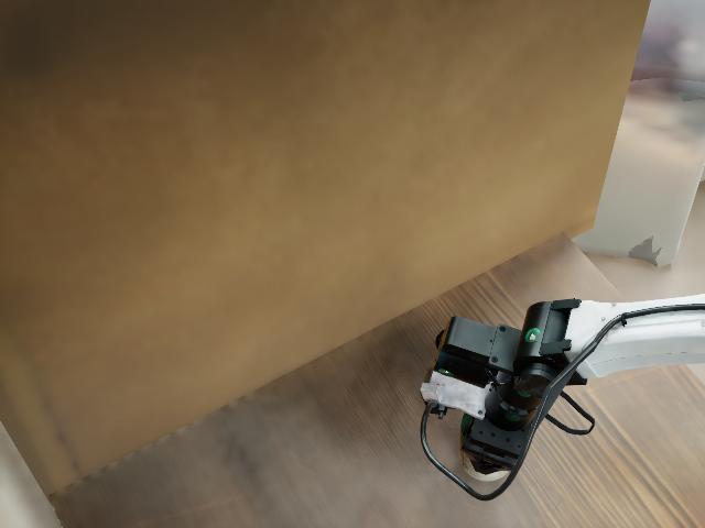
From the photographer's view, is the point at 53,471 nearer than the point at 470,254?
Yes

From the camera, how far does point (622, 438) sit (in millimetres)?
1384

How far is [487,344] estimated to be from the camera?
113.2 centimetres

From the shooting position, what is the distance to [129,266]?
3.670 feet

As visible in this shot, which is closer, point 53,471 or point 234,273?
point 234,273

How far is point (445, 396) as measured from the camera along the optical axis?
4.050 ft

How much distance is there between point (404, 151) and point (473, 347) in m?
0.238

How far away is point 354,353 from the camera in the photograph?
1478 mm

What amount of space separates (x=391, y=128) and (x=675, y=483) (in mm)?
573

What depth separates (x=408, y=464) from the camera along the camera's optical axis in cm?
137.9

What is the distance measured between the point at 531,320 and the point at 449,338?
0.290ft

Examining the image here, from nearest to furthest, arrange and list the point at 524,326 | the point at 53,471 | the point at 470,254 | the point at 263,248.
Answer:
1. the point at 524,326
2. the point at 263,248
3. the point at 53,471
4. the point at 470,254

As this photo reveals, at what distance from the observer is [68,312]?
1124mm

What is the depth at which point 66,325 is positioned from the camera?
3.733ft

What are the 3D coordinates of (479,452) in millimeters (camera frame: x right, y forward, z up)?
(142, 1225, -211)

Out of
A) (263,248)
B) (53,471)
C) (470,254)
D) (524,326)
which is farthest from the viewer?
(470,254)

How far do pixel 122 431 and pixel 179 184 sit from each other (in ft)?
1.403

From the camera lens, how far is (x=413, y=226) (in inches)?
53.08

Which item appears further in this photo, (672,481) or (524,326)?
(672,481)

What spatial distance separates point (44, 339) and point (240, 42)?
392 millimetres

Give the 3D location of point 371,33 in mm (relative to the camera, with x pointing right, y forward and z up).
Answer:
(18, 1042, 220)

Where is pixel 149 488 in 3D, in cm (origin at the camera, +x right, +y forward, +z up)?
(-25.6, 138.0, -28.4)

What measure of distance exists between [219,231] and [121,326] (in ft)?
0.508
